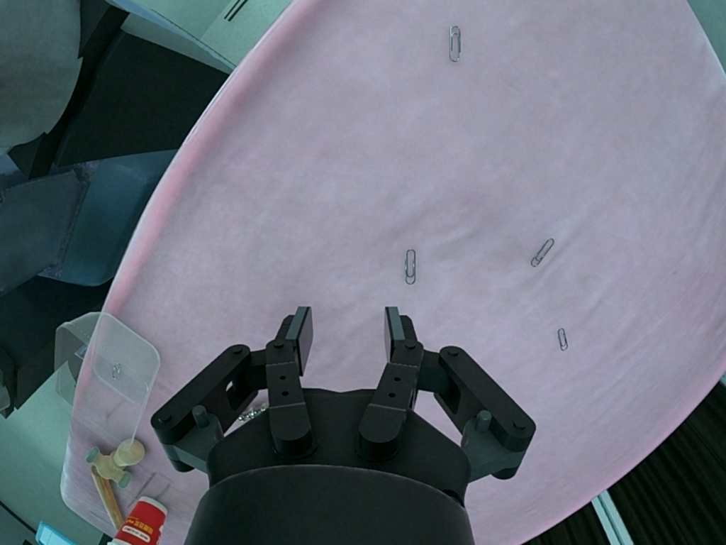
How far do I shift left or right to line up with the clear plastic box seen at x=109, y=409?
11.0 inches to the left
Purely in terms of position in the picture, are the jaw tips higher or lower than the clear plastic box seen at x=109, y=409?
higher
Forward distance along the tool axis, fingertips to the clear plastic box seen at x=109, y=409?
2.1 inches
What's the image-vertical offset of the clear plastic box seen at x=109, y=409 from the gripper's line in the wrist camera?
6.1 inches down
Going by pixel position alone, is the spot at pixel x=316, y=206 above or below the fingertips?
above
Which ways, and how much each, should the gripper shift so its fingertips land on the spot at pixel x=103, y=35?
7.8 inches to the left, 8.2 inches up, 2.5 inches forward
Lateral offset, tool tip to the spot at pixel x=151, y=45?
7.4 inches to the left
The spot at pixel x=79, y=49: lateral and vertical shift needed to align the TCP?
8.4 inches to the left, 7.8 inches up
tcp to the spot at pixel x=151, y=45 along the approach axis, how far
4.8 inches
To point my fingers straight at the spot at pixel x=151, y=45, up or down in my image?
up
